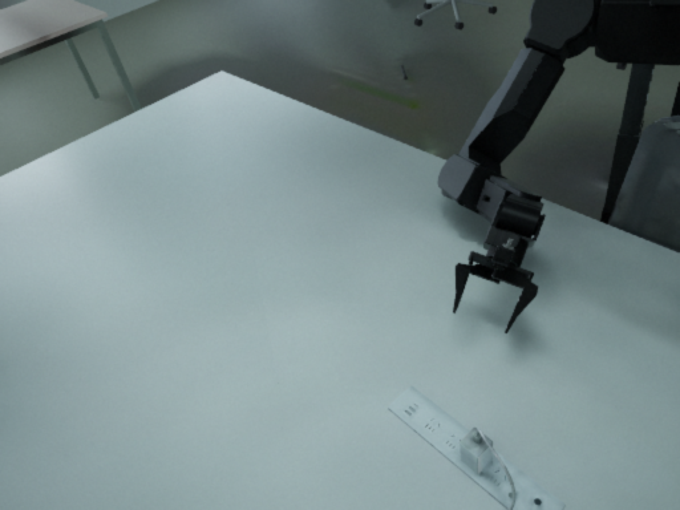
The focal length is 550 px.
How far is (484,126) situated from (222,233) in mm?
667

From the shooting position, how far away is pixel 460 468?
32.16 inches

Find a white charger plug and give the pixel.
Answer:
(480, 453)

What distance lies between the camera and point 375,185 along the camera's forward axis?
1.402m

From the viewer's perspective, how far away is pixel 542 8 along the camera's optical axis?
106.1cm

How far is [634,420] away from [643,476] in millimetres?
88

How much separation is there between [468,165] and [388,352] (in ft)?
1.316

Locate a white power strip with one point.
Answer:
[446, 428]

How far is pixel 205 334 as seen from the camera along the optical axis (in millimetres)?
1114

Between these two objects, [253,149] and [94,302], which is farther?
[253,149]

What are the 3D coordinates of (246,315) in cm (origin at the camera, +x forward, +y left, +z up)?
(113.4, 19.4, -12.5)

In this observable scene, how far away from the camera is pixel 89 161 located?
69.69 inches

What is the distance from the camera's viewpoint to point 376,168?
1.460 m

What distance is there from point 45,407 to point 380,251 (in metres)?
0.735

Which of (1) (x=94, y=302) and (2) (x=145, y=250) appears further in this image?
(2) (x=145, y=250)

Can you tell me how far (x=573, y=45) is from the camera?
42.15 inches

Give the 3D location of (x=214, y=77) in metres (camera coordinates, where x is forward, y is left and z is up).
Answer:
(2.117, 0.486, 0.687)

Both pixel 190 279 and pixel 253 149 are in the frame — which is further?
pixel 253 149

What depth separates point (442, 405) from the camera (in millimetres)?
903
